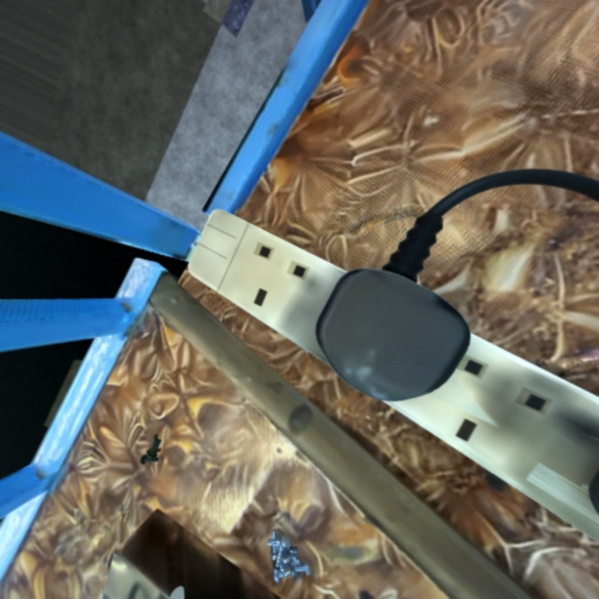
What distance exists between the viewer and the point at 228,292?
0.119 m

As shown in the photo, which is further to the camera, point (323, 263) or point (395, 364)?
point (323, 263)

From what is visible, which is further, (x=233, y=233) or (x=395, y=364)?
(x=233, y=233)

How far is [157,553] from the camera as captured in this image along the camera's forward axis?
13.6cm

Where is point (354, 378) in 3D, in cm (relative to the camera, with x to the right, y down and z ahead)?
(2.0, 2.9, 7.6)

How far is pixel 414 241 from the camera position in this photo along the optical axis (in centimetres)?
7.8

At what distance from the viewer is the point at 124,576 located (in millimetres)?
129

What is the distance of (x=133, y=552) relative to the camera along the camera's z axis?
0.133m

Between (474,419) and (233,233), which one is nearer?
(474,419)

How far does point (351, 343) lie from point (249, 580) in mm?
187

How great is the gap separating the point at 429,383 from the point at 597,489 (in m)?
0.069

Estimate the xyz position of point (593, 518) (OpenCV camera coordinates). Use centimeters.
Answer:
(10.7, 8.0, 7.4)

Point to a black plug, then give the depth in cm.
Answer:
[417,346], 7.1 cm

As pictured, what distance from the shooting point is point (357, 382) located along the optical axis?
7.5 cm

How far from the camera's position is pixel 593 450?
0.075 m

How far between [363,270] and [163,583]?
0.713 ft

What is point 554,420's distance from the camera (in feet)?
0.256
